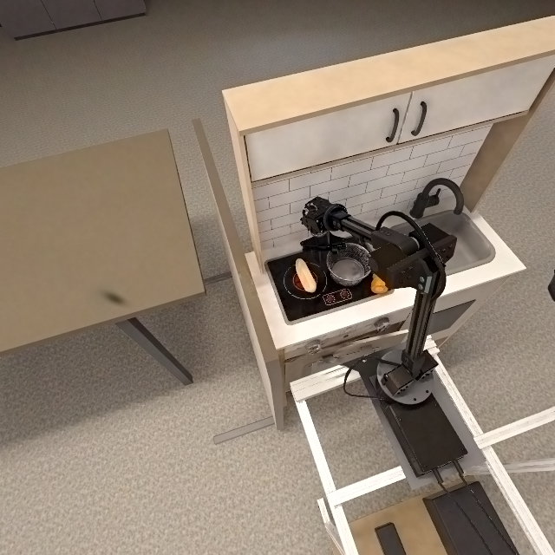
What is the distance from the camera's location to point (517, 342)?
1.42m

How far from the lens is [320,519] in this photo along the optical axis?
113.4 cm

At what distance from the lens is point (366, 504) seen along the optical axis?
3.772 ft

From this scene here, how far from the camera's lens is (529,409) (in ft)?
4.19

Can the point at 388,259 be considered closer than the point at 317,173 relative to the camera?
Yes

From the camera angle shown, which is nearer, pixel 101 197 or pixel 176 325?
pixel 101 197

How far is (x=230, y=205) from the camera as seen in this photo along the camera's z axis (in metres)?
1.93

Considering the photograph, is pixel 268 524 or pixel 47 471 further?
pixel 47 471

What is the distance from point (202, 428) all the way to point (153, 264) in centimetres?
75.0

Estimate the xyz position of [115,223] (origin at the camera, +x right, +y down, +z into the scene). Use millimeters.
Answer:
(-474, -159, 980)

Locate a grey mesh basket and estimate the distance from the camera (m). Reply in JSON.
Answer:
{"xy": [344, 269], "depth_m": 0.846}

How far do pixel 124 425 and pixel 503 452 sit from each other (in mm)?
1429

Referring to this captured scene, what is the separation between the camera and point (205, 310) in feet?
5.18

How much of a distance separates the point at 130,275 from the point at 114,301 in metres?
0.08

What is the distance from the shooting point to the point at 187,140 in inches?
89.39

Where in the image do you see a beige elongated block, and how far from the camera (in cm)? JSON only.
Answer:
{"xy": [303, 276], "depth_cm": 81.0}

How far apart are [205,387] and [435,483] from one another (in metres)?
0.92

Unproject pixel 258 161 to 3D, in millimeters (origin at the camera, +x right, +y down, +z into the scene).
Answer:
(-33, -202, 585)

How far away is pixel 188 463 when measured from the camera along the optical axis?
124.4cm
